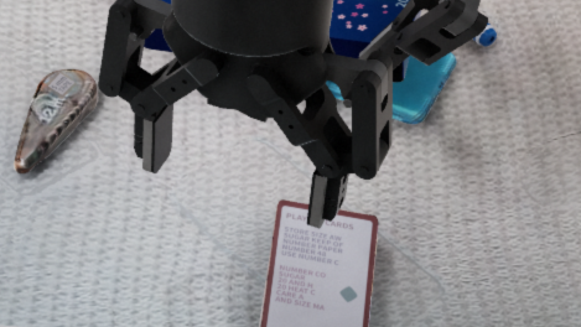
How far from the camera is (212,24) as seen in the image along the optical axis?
63.2 cm

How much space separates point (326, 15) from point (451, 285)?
0.244 m

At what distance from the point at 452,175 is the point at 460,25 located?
122mm

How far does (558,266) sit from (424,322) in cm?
9.0

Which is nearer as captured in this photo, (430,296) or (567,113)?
(430,296)

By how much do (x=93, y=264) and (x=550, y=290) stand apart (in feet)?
0.878

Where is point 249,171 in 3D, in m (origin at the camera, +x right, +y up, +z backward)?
(-0.025, -0.005, -0.892)

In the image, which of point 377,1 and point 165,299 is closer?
point 165,299

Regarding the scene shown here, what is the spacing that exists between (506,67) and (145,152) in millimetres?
311

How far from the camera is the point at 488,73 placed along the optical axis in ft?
3.107

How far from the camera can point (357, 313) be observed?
2.600ft

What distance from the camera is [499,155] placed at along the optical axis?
900mm

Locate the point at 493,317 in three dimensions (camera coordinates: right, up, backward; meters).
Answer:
(0.116, -0.088, -0.820)

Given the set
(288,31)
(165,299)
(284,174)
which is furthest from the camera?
(284,174)

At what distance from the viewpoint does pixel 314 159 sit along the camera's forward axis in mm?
694

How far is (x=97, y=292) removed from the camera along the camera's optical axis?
83.1 centimetres

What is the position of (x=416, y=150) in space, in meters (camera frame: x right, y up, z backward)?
(0.080, 0.008, -0.903)

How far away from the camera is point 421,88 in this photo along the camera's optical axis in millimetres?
926

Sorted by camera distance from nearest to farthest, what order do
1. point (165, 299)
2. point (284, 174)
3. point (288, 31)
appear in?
point (288, 31) < point (165, 299) < point (284, 174)

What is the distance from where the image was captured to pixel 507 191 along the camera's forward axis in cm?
88.1

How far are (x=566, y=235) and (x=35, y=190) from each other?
0.325 metres

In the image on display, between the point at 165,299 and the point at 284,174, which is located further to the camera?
the point at 284,174

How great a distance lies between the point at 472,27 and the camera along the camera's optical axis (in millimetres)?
801
